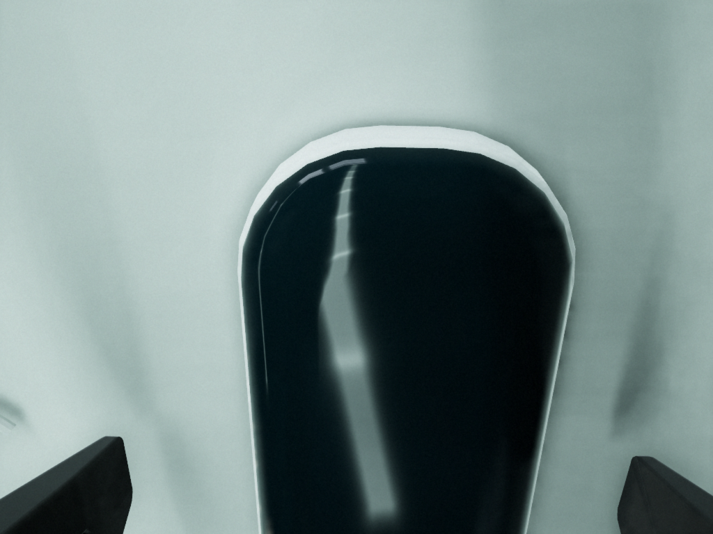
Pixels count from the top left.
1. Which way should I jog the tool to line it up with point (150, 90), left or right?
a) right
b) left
b)
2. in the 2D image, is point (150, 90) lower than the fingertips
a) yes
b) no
b)
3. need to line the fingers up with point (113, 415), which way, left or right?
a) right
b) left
b)
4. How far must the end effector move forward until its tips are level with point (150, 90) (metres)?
0.012 m
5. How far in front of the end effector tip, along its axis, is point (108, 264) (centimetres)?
1.2 cm
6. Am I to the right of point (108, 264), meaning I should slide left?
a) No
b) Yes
b)
